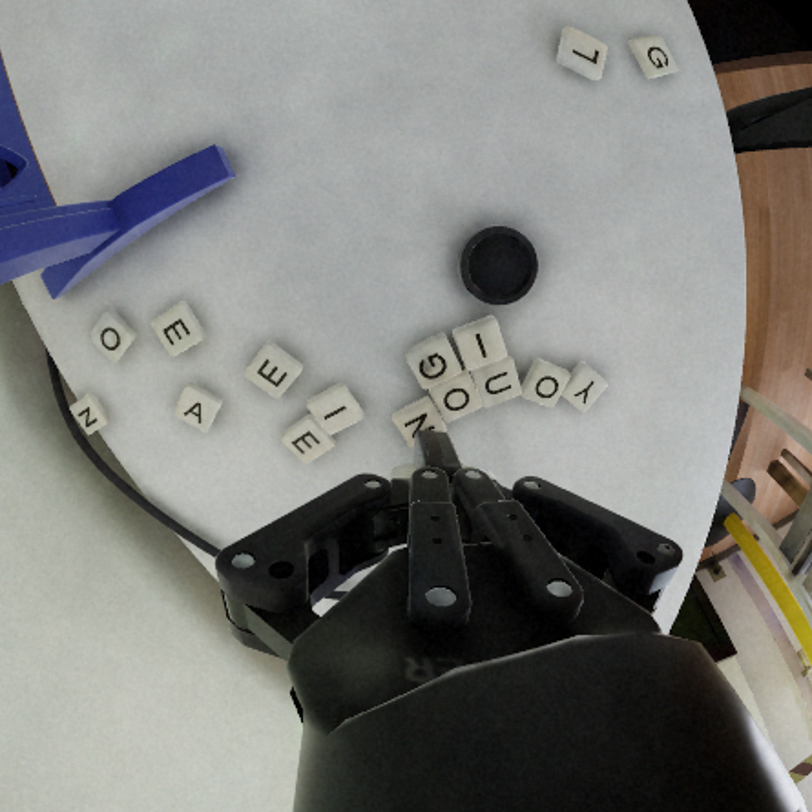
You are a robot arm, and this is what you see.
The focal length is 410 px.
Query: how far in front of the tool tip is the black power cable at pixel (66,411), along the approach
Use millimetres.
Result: 17 mm
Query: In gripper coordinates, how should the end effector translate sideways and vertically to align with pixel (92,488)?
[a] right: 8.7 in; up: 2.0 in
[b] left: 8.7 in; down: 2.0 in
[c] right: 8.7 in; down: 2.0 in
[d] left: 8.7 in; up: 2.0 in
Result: b
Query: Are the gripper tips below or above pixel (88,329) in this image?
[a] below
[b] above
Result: a
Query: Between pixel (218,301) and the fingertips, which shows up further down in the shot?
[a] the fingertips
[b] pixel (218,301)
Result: a
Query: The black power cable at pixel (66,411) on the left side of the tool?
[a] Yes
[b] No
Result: a
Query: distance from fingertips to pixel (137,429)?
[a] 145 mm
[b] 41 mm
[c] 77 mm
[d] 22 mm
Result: a
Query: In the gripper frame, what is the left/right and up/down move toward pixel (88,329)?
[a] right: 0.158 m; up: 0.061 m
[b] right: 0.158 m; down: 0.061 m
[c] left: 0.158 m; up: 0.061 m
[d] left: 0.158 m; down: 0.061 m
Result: c
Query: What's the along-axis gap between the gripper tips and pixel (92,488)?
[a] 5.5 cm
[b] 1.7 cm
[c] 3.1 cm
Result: a
